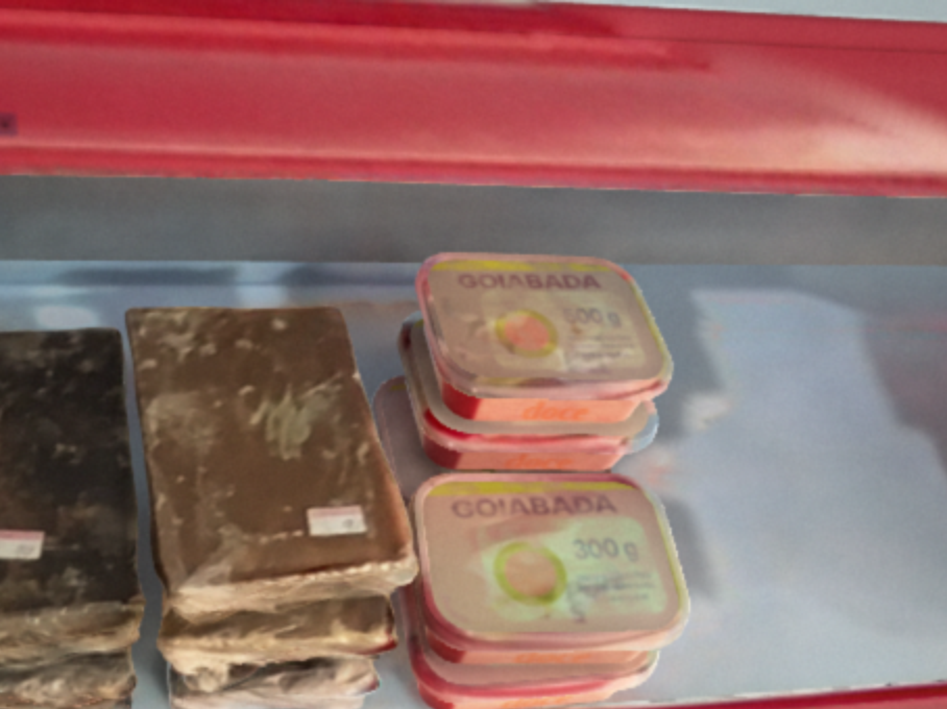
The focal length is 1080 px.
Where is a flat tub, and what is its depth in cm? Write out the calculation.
Location: (514, 536)
Edge pixels: (548, 473), (548, 663)
Span in pixels = 663 - 473 = 190 px
Actual span ≈ 8.3 cm
Distance from the camera = focal length · actual span / span in pixels = 1080 · 8.3 / 190 = 47.2 cm
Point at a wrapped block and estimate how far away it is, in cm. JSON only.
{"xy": [61, 528], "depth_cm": 39.3}
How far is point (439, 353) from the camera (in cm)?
47.0
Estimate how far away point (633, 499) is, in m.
0.482
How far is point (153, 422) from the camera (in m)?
0.419
